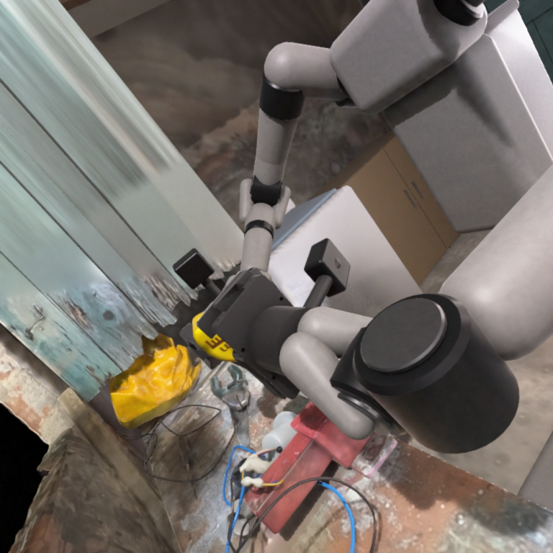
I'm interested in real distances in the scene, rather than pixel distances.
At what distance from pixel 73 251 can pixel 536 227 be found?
87.9cm

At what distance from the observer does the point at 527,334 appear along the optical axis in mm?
167

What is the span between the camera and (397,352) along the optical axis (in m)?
0.17

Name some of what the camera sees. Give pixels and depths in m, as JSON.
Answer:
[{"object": "green handled pliers", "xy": [232, 389], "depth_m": 0.738}, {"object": "thin dark cord", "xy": [182, 446], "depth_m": 0.688}, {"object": "long blue wire", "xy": [340, 497], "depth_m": 0.379}, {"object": "wooden batten", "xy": [97, 430], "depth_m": 0.721}, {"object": "black wire", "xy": [240, 546], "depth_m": 0.299}]

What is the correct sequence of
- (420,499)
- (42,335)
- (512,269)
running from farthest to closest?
(42,335), (420,499), (512,269)

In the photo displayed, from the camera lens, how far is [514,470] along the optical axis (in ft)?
3.90

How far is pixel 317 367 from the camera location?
0.800ft

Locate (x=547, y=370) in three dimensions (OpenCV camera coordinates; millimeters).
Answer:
(1051, 364, 1395)

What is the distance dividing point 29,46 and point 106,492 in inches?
39.39

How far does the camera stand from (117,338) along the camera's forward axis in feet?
2.75

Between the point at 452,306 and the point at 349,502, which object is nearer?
the point at 452,306

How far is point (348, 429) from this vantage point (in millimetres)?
225

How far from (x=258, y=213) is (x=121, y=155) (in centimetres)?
43.7

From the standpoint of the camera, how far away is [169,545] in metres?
0.61

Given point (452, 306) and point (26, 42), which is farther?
point (26, 42)

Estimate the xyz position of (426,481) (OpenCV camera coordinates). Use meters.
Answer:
(0.144, 0.196, 0.344)

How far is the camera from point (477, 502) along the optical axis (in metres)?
0.30

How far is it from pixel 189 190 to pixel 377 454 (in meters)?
0.86
